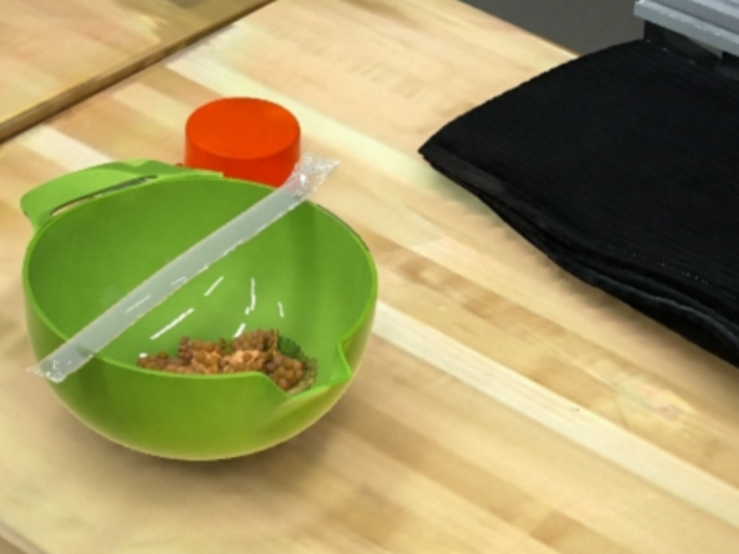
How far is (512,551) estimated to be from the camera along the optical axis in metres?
1.282

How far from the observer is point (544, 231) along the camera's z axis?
1488 mm

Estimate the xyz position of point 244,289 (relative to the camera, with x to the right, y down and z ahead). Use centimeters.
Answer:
(-7.0, 0.7, 140.7)

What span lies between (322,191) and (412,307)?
0.131m

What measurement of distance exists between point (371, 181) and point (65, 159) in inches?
7.51

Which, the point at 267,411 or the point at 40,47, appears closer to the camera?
the point at 267,411

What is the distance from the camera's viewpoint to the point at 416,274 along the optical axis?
1480mm

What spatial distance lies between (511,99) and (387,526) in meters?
0.403

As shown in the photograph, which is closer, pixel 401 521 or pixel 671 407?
pixel 401 521

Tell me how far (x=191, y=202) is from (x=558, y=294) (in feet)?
0.746

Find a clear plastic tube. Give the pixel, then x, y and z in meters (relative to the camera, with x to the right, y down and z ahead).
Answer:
(82, 347), at (-0.142, 0.035, 1.241)

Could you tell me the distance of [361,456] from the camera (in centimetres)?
133.9

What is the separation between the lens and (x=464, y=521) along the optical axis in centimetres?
130.0

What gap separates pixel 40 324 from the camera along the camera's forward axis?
1274 mm

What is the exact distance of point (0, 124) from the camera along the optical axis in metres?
1.594

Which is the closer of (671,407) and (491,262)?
(671,407)

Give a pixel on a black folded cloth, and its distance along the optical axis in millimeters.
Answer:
(649, 199), 1515 millimeters

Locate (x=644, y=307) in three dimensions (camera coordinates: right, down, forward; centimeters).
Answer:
(15.8, 1.8, 144.8)

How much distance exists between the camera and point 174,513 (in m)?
1.294
